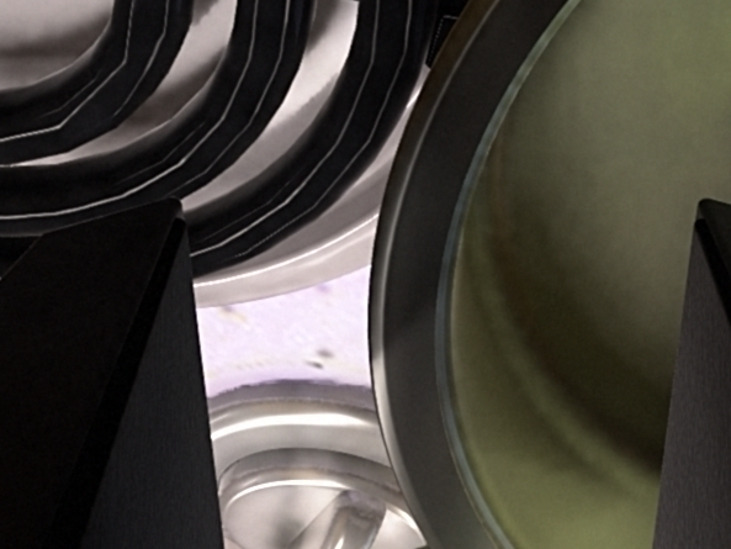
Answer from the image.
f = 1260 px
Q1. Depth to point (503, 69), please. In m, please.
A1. I'd say 0.078 meters.

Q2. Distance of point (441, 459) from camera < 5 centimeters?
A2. No.

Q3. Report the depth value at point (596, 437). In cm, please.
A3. Depth: 12.5 centimeters.

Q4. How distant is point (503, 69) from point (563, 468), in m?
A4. Around 0.052 meters.

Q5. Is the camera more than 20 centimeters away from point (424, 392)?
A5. No.

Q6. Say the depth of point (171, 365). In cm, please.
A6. It's 7.1 centimeters away.

